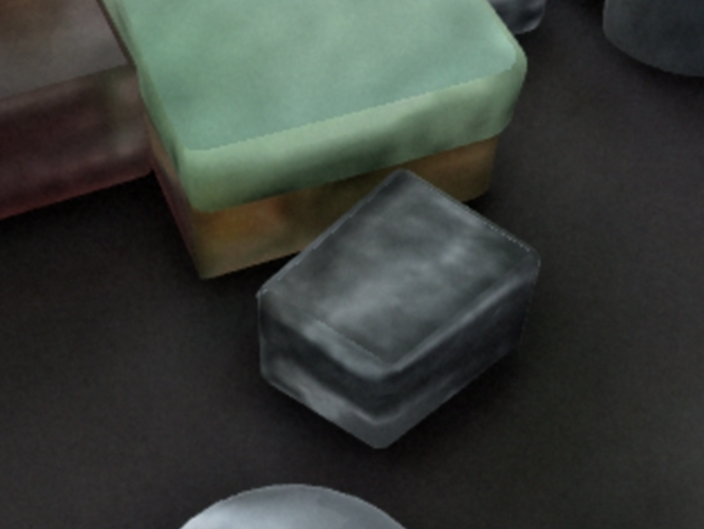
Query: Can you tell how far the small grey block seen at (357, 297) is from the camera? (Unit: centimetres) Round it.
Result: 24 centimetres
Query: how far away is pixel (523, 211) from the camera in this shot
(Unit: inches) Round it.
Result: 12 inches
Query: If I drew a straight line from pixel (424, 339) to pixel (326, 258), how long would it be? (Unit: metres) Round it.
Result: 0.03 metres
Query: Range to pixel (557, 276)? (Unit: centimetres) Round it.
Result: 29 centimetres
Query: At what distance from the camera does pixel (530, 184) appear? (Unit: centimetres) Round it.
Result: 31 centimetres
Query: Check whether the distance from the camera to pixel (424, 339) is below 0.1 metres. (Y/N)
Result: N
